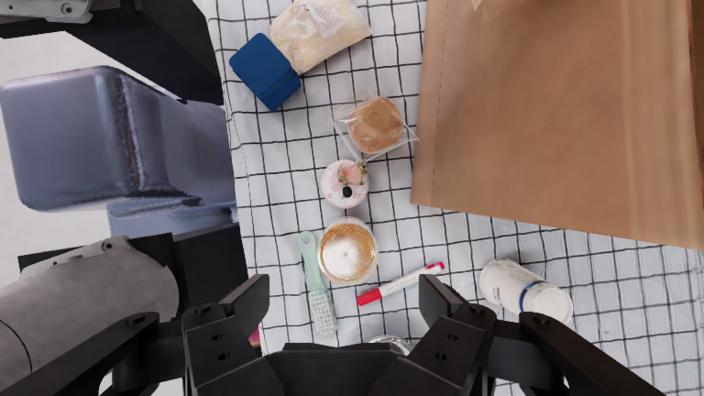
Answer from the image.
Q1. Looking at the image, how far left or right of the fingertips is the round food container seen at (352, 240)?
A1. Right 0.5 cm.

Q2. Which direction and how far sideways to align the fingertips with the bread bun?
Options: right 3.6 cm | left 3.6 cm
A2. right 3.6 cm

Q3. How far should the end effector advance along its axis to be level with the round food container seen at (352, 240)?
Options: 9.4 cm | 14.9 cm
A3. 14.9 cm

Q4. remaining end effector advance to the bread bun?
Options: 28.3 cm | 9.6 cm | 16.5 cm | 48.6 cm
A4. 16.5 cm

Q5. What side-to-side motion aligns the claw with the point at (220, 294)?
Options: right 24.8 cm | left 24.8 cm
A5. left 24.8 cm

Q6. Operator question: is the point at (390, 49) to the gripper's left in this view?
Options: No | Yes
A6. No

